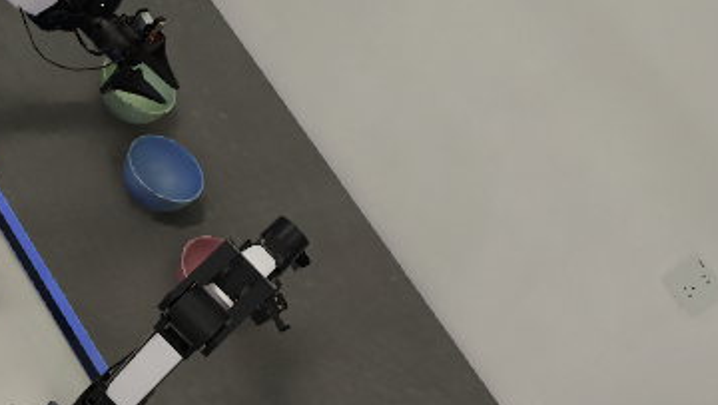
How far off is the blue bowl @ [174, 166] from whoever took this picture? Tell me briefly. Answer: The camera is separated from the blue bowl @ [174, 166] by 1.94 m.
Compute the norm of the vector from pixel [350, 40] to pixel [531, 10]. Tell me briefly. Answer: As the crow flies, pixel [350, 40] to pixel [531, 10] is 0.42 m.
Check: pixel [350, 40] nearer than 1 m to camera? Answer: No.
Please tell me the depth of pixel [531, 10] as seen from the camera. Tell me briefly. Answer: Relative to the camera, pixel [531, 10] sits at a depth of 1.95 m.
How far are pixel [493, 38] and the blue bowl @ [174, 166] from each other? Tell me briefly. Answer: The actual distance between pixel [493, 38] and the blue bowl @ [174, 166] is close to 0.63 m.
